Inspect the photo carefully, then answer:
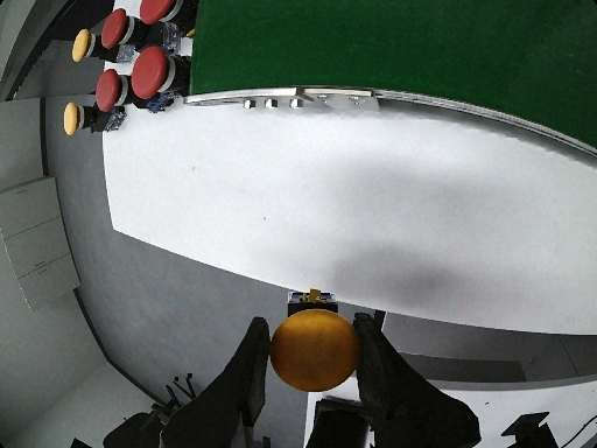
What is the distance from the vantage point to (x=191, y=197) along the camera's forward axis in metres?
0.238

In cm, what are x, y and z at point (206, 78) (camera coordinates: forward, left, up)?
(11.8, 5.0, 8.0)

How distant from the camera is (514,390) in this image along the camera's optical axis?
17.9 centimetres

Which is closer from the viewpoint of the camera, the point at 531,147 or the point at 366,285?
the point at 531,147

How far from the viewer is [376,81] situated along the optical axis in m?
0.093

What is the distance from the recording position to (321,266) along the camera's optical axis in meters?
0.211

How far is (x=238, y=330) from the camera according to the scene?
141.7 cm

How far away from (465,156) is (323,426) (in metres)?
0.309

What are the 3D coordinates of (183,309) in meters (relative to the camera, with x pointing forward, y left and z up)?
(1.567, 0.791, -0.590)

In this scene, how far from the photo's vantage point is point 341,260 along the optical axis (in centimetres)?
20.3

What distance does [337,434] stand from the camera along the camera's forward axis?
214 mm

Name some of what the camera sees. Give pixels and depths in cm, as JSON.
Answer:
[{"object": "yellow button", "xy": [320, 358], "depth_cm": 9.0}, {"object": "conveyor", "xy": [272, 93], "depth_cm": 10.9}, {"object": "red button", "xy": [173, 76], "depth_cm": 13.7}]

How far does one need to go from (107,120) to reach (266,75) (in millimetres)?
242

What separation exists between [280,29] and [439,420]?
0.159 meters

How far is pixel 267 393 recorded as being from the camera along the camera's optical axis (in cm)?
157.6

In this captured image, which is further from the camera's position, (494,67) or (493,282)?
(493,282)

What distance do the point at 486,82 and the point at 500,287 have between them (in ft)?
0.540

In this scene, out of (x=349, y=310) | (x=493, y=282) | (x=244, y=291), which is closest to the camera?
(x=493, y=282)
